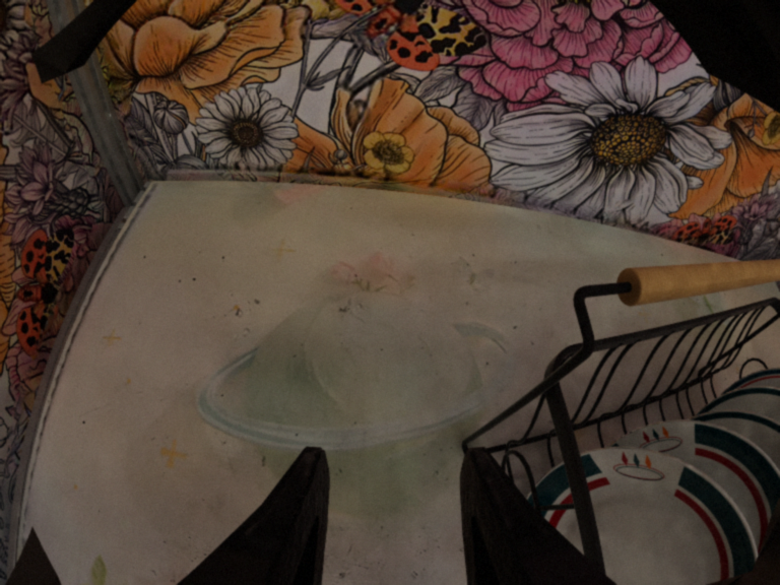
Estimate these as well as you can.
TCP approach distance the black wire dish rack seen at (x=678, y=283) (centimetres)	5.4
closer object to fingertips point (x=217, y=391) vs point (x=333, y=445)	point (x=333, y=445)
the black wire dish rack seen at (x=678, y=283) side relative to gripper (left/right)	right
L/R offset from the gripper to point (x=221, y=512) (centimetres; positive means right)	-12.6
tool tip to point (x=221, y=512) along axis (centimetres)	4.8
